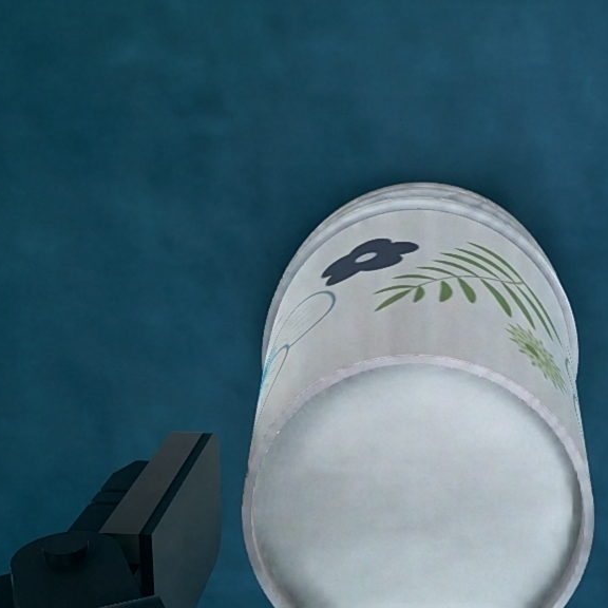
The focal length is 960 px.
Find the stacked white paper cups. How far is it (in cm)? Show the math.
Position in the image: (364, 343)
Endpoints: (257, 403), (578, 403)
Apparent span = 578 - 257 = 321 px
Actual span ≈ 5.1 cm
Depth = focal length * actual span / apparent span = 960 * 5.1 / 321 = 15.3 cm
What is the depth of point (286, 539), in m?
0.149
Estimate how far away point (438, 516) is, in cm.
14.7
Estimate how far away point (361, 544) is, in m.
0.149
